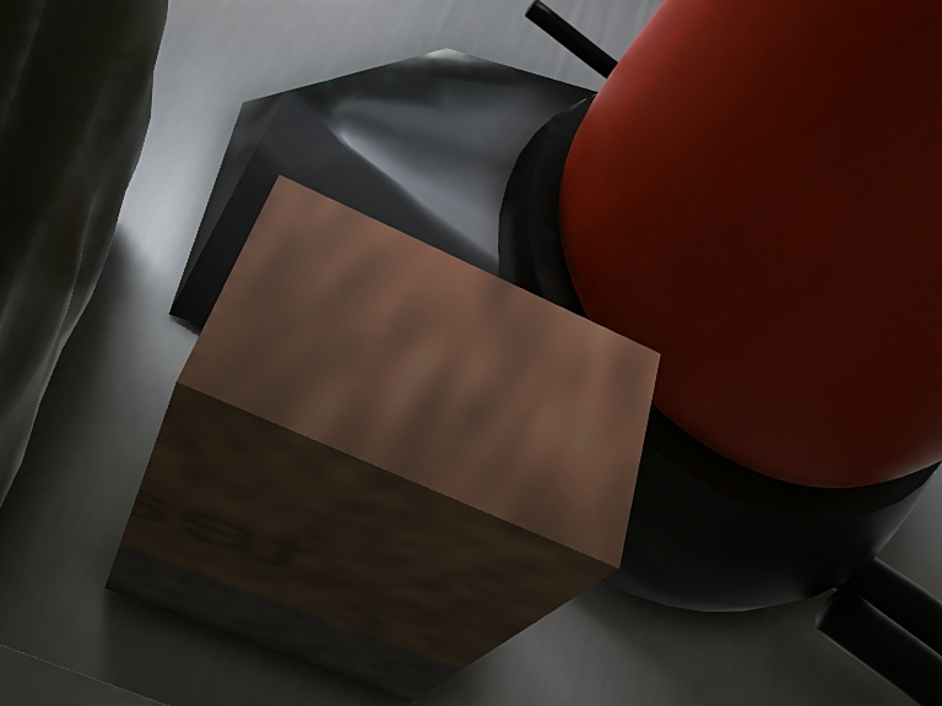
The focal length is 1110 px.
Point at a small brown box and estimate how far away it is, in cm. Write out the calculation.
Pixel: (406, 516)
Edge pixels: (179, 375), (606, 576)
Apparent size = √((606 − 179)² + (576 − 375)²) = 472 px
Real size ≈ 6.0 cm
Distance = focal length × real size / apparent size = 1110 × 6.0 / 472 = 14.1 cm
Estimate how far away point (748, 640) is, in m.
0.247
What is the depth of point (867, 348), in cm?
17.5
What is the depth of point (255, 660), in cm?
20.3
